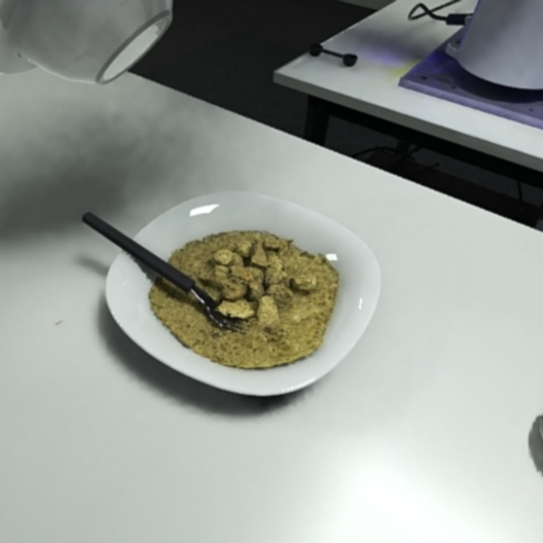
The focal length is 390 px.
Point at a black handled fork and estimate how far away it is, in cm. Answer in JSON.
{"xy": [151, 261], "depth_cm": 32.8}
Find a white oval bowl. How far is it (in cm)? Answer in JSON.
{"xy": [309, 230], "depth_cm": 37.4}
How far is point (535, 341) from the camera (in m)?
0.34
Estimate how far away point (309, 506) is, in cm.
25.8
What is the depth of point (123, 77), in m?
0.63
